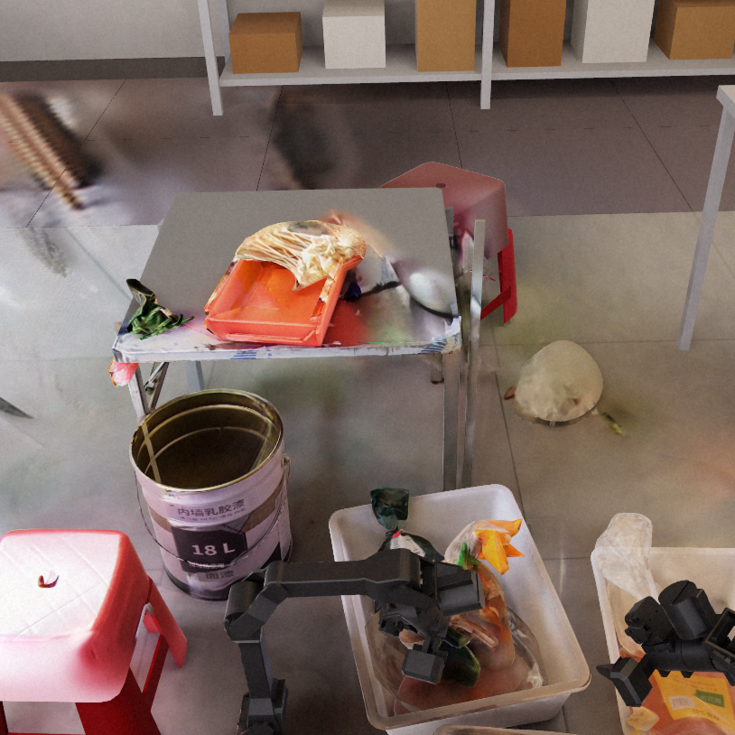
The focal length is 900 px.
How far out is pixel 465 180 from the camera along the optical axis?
2439mm

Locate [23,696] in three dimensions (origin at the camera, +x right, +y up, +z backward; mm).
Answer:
(-553, -530, -1489)

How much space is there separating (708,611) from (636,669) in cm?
14.5

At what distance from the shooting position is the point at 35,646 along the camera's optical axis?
4.704ft

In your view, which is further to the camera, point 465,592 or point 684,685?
point 684,685

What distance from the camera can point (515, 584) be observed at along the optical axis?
1837 millimetres

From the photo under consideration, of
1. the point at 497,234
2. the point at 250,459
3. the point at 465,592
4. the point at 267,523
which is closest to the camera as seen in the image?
the point at 465,592

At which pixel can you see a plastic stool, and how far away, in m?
(83, 602), 1.475 m

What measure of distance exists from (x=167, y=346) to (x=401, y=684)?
0.76 meters

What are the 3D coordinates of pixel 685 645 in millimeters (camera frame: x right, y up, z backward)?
(458, -399, -1297)

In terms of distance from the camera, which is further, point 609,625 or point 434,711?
point 609,625

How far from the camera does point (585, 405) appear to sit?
90.77 inches

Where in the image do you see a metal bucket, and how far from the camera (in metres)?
(237, 438), 1.994 metres

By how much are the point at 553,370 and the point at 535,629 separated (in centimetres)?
83.1

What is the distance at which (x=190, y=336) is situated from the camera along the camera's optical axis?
171.5cm

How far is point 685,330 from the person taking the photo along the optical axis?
8.174 ft

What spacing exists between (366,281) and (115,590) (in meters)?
0.77

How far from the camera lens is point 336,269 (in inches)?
68.88

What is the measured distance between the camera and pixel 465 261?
2.38 m
